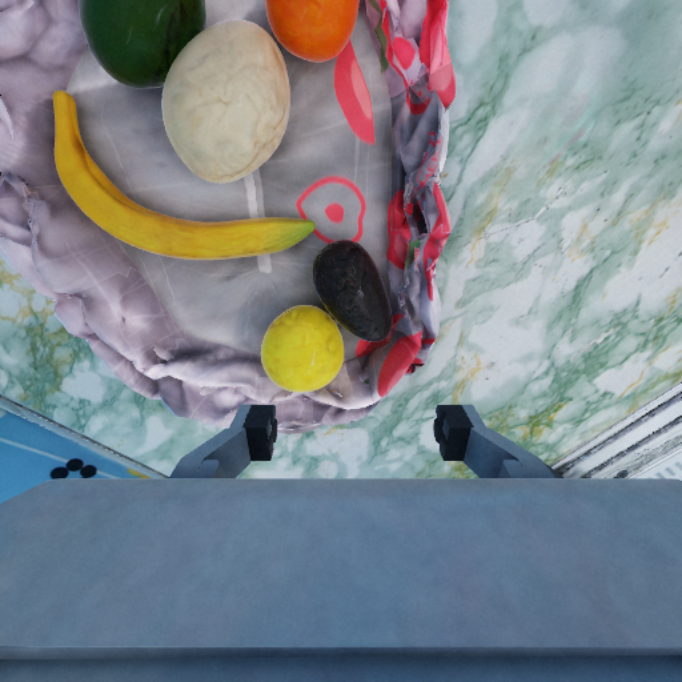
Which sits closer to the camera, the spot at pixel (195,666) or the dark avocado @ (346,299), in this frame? spot at pixel (195,666)
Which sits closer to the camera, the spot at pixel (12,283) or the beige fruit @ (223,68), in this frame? beige fruit @ (223,68)
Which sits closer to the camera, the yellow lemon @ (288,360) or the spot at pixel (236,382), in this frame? yellow lemon @ (288,360)
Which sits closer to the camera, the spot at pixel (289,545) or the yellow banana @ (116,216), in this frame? spot at pixel (289,545)
